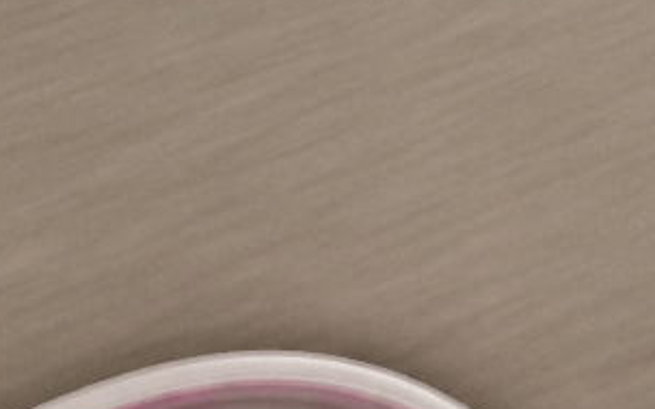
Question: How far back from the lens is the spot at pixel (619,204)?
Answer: ~23.8 centimetres

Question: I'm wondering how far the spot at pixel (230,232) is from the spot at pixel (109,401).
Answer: ~4.2 centimetres

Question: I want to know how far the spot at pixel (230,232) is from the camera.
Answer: ~22.7 centimetres

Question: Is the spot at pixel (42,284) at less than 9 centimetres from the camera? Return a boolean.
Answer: False

